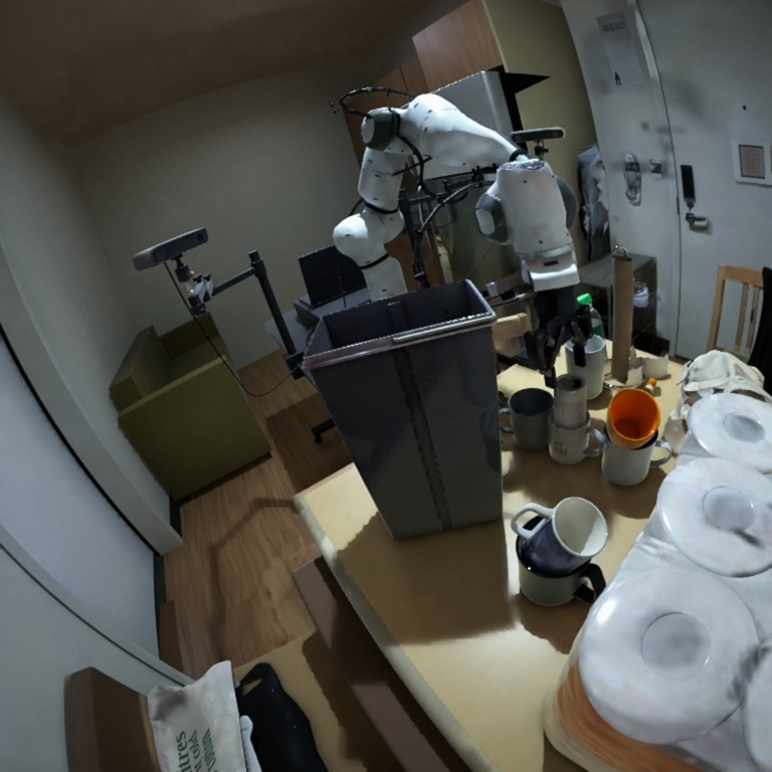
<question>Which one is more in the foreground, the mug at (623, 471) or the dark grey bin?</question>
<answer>The dark grey bin.</answer>
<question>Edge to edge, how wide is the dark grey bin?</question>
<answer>About 202 mm across.</answer>
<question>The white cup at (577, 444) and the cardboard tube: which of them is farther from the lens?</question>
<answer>The cardboard tube is farther.</answer>
